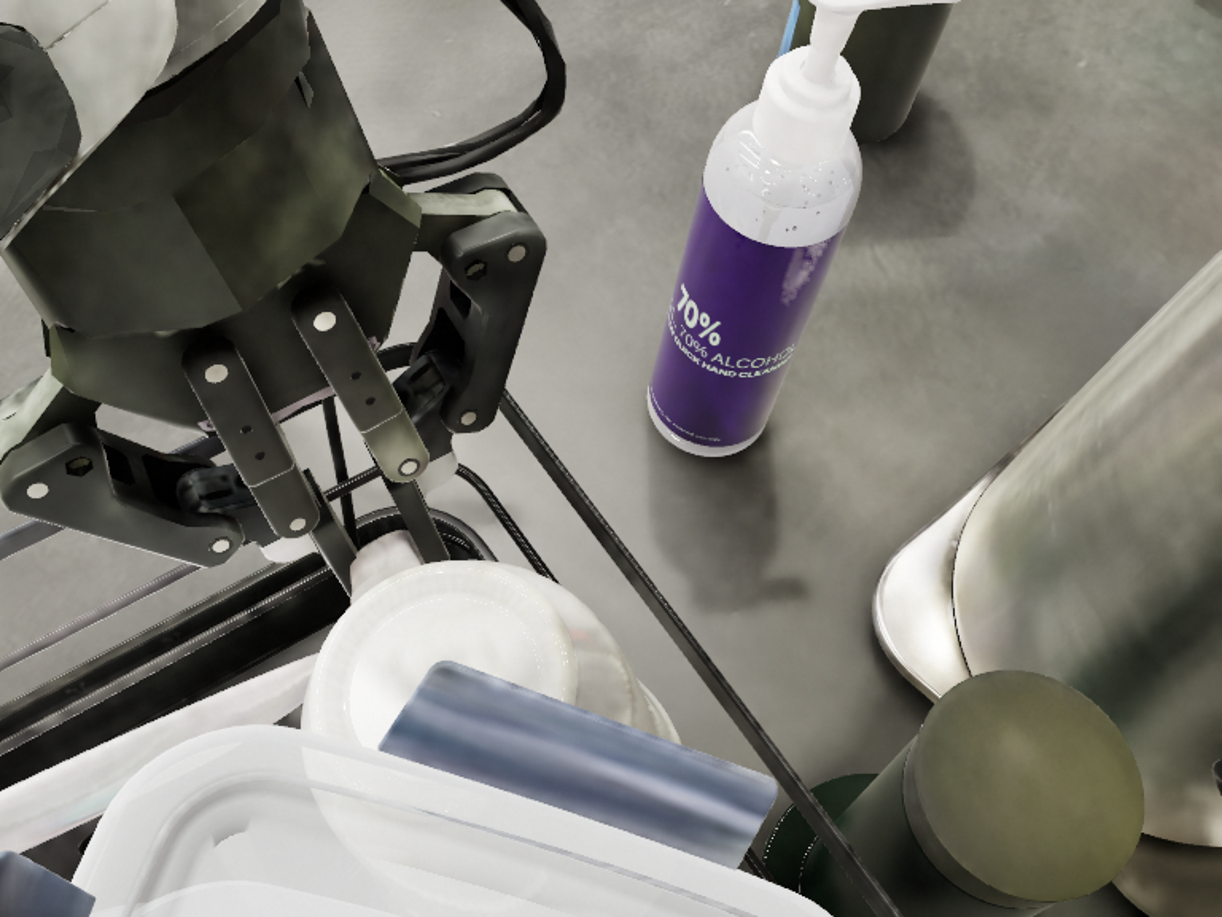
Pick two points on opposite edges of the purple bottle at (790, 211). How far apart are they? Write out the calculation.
True size ≈ 4.6 cm
Endpoints: (703, 171), (843, 235)
Size in pixels = sqrt((843 - 703)^2 + (235 - 171)^2) = 154 px
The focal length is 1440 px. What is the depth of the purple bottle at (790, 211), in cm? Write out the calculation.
Distance = focal length * true size / size in pixels = 1440 * 4.6 / 154 = 43.0 cm
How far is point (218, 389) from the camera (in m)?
0.308
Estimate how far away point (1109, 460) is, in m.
0.403
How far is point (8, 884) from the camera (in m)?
0.230
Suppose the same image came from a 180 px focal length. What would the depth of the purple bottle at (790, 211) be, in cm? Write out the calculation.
Distance = focal length * true size / size in pixels = 180 * 4.6 / 154 = 5.4 cm
